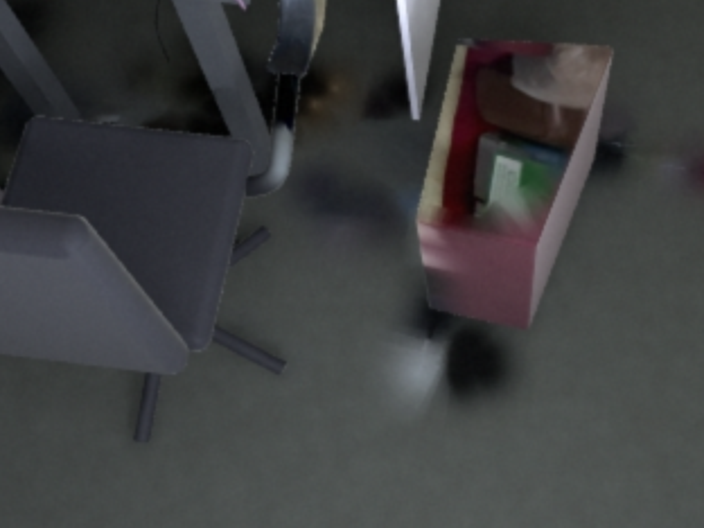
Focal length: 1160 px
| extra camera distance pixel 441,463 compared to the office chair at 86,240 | 0.9m |
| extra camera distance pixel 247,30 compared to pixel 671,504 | 0.5m |
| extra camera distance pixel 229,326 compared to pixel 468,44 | 0.3m |
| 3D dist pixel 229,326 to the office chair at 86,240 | 1.0m |
